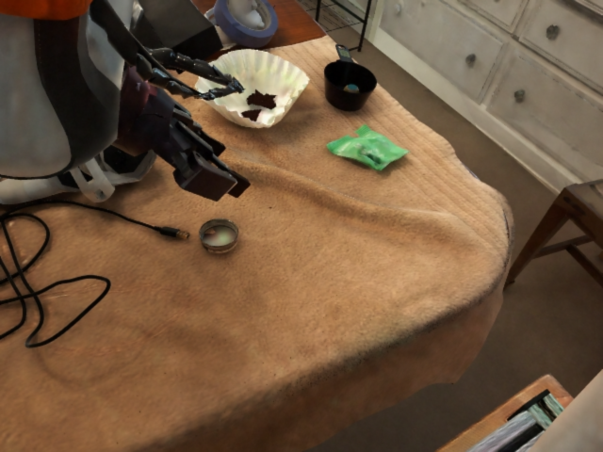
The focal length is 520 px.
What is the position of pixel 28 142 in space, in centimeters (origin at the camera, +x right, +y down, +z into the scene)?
(-12.1, -3.7, 22.9)

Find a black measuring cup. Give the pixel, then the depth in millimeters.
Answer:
[358, 77], 814 millimeters

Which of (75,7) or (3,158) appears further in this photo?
(3,158)

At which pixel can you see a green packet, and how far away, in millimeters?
(373, 144), 714 millimeters

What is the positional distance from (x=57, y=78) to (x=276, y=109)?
58.0 centimetres

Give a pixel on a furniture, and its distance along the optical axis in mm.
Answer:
(416,23), 2166 mm

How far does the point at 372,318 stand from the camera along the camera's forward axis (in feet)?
1.799

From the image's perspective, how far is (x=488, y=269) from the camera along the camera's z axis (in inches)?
23.94

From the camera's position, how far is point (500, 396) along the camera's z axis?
136.3 cm

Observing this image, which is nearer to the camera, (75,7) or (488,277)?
(75,7)

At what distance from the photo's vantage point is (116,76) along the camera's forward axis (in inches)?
10.19

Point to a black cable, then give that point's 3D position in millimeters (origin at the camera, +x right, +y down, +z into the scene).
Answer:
(173, 234), at (-145, 9, 586)

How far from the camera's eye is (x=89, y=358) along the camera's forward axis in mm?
488

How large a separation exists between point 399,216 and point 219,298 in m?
0.241

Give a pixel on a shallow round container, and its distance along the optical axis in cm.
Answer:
(224, 228), 60.8 cm

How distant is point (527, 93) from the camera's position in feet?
6.094

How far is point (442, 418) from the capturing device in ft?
4.278

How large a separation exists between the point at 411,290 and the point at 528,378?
1.023m

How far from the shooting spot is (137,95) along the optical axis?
39.4 cm

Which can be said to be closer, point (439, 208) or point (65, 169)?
point (65, 169)

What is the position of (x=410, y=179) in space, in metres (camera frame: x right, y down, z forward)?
(0.149, -0.064, 0.704)

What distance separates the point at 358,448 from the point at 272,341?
2.753 feet

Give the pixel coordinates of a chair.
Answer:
[584, 211]
